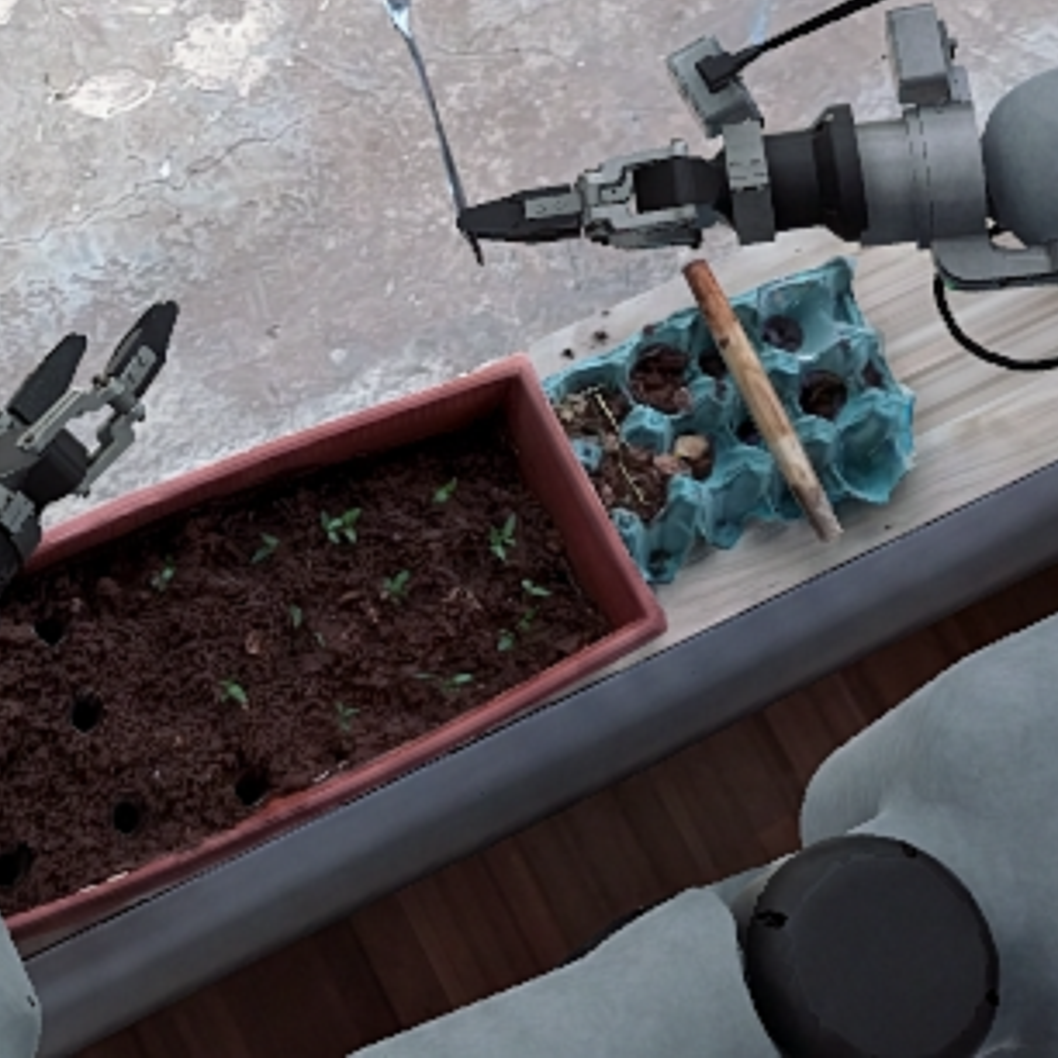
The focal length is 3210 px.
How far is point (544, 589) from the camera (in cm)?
180.2
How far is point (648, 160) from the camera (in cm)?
157.0
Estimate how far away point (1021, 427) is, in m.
2.060
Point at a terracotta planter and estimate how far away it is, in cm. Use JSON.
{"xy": [527, 416], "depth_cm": 184.6}
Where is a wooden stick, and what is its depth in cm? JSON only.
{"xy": [713, 295], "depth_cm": 200.5}
